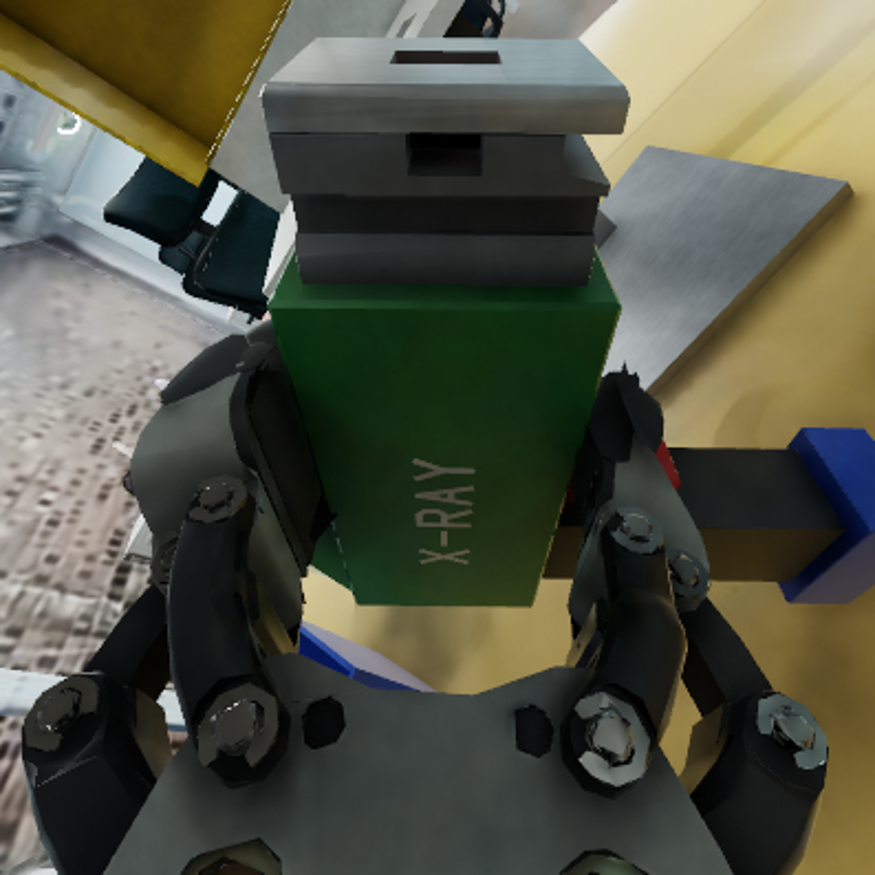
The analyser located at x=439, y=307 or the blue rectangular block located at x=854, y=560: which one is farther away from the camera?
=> Probably the blue rectangular block.
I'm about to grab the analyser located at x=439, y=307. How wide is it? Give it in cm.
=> 5.9 cm
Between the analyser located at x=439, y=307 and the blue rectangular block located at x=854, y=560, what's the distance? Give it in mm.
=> Around 154 mm.
